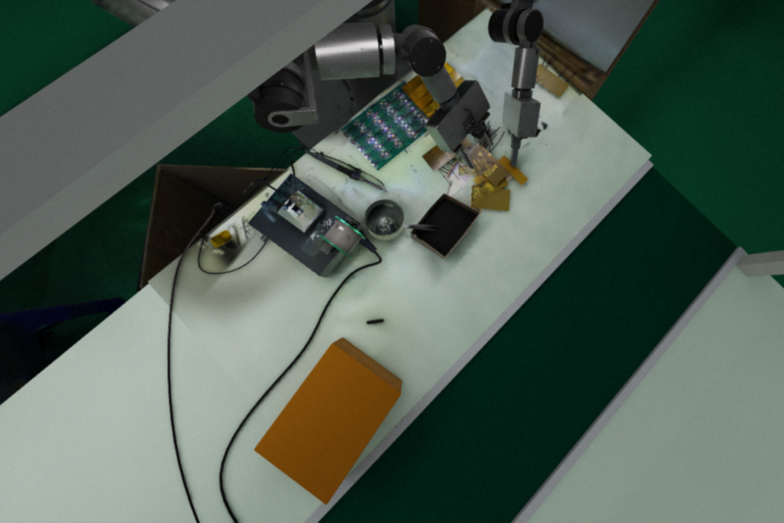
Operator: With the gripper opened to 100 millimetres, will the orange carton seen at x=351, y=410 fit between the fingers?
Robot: no
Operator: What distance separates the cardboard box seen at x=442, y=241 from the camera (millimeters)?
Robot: 837 millimetres
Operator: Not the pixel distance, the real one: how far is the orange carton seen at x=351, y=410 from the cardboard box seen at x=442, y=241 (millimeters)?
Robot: 394 millimetres
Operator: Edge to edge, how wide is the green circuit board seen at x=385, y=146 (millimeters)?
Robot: 193 millimetres
